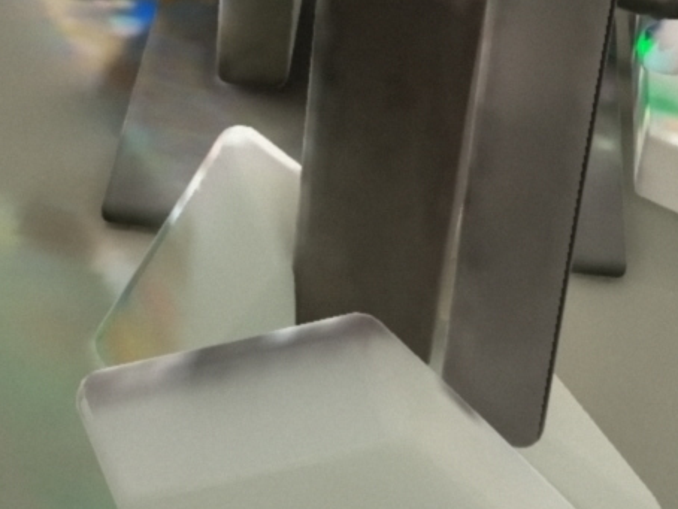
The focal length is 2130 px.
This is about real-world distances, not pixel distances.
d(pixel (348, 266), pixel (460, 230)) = 3.5 in
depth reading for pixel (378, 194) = 23.9 in
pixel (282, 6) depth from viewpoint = 31.3 in
